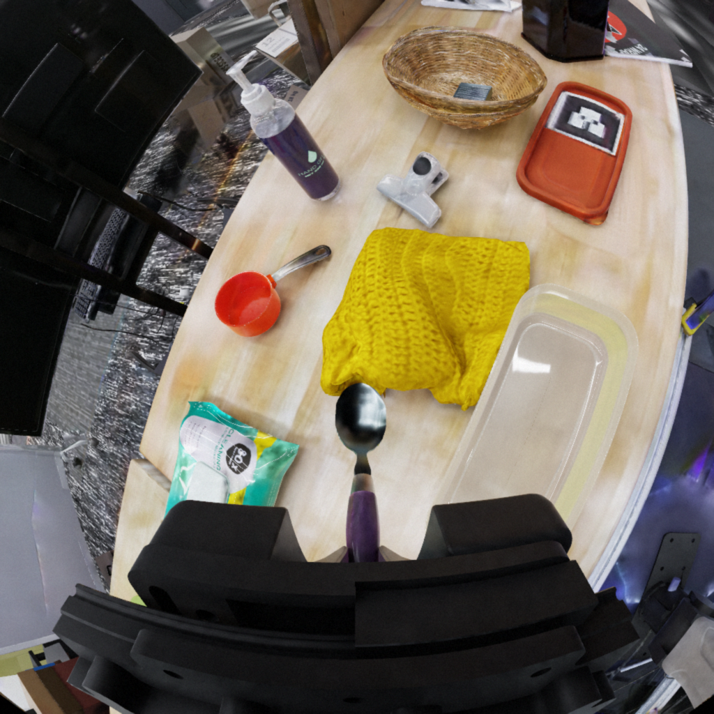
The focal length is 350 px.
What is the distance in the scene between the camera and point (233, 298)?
416mm

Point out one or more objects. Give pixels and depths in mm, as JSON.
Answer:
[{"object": "brown wicker basket", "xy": [503, 104], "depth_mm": 274}, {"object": "red cup", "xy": [247, 291], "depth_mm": 419}, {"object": "spoon", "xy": [356, 431], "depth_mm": 213}, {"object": "red tray", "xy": [567, 139], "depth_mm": 321}, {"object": "purple pump bottle", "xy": [323, 180], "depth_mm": 379}]

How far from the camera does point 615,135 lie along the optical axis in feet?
0.974

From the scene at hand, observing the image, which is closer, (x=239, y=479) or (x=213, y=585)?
(x=213, y=585)

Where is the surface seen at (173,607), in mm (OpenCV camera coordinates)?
(-28, 38, 39)

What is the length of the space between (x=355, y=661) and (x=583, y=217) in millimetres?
410

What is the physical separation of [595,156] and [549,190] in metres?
0.093

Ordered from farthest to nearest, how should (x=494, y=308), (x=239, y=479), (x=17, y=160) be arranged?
(x=17, y=160), (x=239, y=479), (x=494, y=308)

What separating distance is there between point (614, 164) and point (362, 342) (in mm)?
376

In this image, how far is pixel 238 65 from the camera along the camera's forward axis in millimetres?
222

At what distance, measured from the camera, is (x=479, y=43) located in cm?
32.2

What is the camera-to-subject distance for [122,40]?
60.3 centimetres

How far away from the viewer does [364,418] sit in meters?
0.218

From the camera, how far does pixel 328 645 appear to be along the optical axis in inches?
1.27

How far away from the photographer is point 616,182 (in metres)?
0.285

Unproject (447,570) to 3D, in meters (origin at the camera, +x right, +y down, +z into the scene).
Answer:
(0.011, 0.025, 0.035)

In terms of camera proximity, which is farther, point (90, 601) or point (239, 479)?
point (239, 479)

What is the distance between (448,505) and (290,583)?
0.026 m
